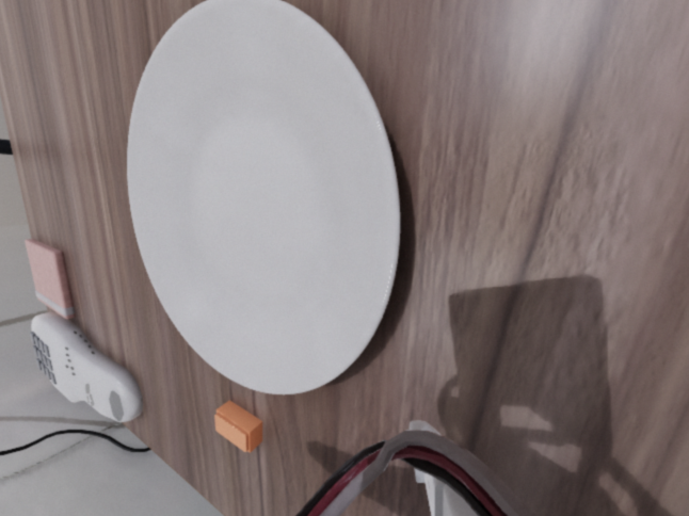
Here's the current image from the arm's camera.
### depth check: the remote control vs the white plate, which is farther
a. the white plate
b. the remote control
b

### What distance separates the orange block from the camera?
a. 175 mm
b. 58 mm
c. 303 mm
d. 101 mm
a

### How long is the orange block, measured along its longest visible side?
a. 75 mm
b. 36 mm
b

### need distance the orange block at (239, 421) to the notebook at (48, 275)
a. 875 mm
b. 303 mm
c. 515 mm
b

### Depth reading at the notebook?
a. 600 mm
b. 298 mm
b

